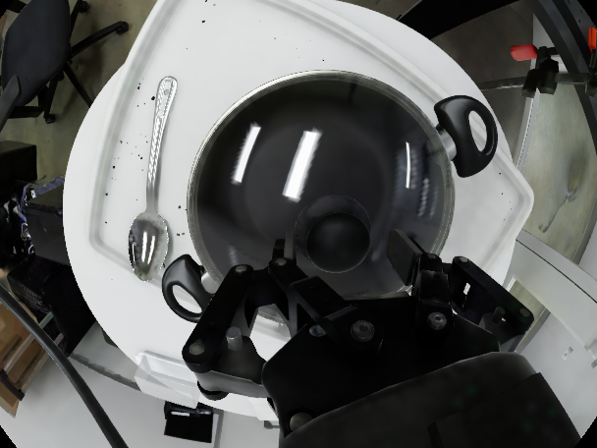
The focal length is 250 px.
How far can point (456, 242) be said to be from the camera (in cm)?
34.1

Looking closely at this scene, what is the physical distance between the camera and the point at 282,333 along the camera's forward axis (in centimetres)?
37.0

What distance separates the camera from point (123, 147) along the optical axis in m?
0.268

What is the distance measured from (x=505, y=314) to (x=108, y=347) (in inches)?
58.92

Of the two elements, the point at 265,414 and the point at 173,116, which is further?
the point at 265,414

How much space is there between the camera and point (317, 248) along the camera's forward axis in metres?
0.161

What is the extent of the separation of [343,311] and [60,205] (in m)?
0.923

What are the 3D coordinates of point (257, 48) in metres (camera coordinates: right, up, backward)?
(-0.047, 0.204, -0.235)

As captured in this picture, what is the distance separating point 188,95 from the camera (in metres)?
0.252

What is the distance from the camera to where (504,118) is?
0.911m

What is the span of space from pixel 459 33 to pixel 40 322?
86.33 inches

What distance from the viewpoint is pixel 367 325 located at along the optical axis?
0.065 m

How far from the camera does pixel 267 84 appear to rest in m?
0.161

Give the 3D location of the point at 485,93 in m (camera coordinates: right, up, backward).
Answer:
(0.940, 0.648, -0.866)

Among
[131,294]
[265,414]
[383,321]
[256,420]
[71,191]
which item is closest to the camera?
[383,321]

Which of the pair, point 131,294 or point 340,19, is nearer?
point 340,19

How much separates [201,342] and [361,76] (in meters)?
0.192
